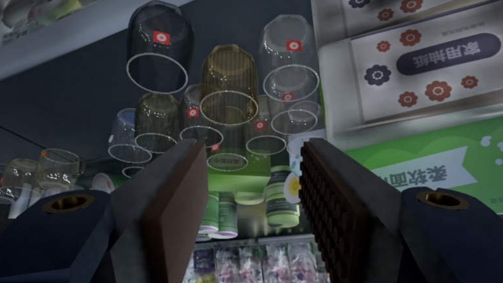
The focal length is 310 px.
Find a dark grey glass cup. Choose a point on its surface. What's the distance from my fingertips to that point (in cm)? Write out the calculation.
Where the fingertips would meet: at (253, 172), depth: about 10.1 cm
Dark grey glass cup: at (160, 32), depth: about 36.4 cm
Forward = object depth - fingertip depth = 36.4 - 10.1 = 26.3 cm
Right of the fingertips: about -10.9 cm
Down from the fingertips: about -17.5 cm
Straight-line distance = sqrt(forward^2 + right^2 + down^2) = sqrt(26.3^2 + (-10.9)^2 + (-17.5)^2) = 33.4 cm
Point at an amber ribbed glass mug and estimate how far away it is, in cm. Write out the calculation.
Pixel: (224, 85)
Edges: (229, 44), (229, 125)
Size in the image = 125 - 44 = 81 px
True size: about 11.8 cm
Depth = focal length * true size / size in the image = 310 * 11.8 / 81 = 45.2 cm
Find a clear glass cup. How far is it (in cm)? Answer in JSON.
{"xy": [282, 60], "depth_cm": 38.1}
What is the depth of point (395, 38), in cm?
29.5
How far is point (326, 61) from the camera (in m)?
0.313
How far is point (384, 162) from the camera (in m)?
0.293
